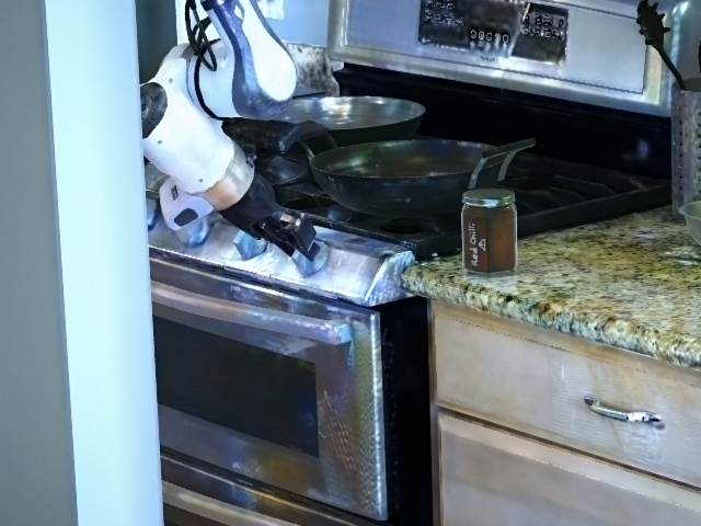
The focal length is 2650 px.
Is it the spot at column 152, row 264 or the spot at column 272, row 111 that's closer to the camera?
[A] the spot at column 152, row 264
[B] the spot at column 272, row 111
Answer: B
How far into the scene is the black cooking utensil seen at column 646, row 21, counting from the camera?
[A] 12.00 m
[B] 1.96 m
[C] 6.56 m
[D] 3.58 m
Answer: D
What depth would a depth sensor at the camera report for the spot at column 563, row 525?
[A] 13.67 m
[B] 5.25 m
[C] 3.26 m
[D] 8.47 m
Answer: C
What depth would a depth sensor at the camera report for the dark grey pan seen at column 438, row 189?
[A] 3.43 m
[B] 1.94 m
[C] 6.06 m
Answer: A
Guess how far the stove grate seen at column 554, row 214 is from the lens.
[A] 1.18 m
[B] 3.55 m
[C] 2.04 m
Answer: B
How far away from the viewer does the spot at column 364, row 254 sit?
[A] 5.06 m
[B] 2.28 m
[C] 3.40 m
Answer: C
